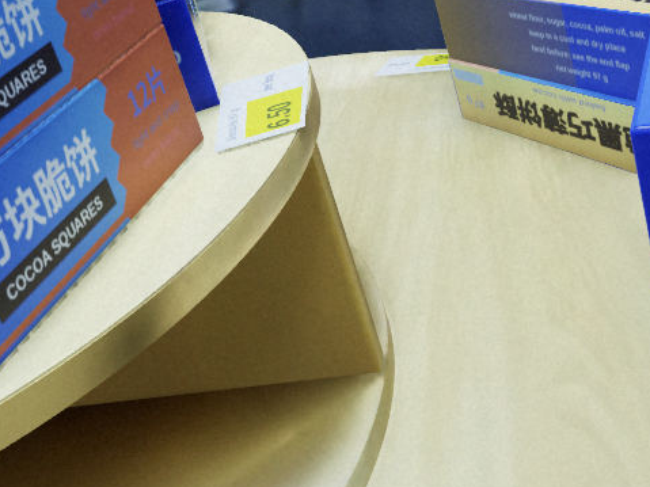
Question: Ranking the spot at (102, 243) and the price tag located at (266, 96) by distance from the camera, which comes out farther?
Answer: That's the price tag located at (266, 96).

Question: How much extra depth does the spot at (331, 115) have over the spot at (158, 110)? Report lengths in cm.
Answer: 41 centimetres farther.

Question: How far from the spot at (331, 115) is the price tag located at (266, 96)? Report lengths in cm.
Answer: Straight line: 36 centimetres.

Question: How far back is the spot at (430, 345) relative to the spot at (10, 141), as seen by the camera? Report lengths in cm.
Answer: It's 20 centimetres farther away.

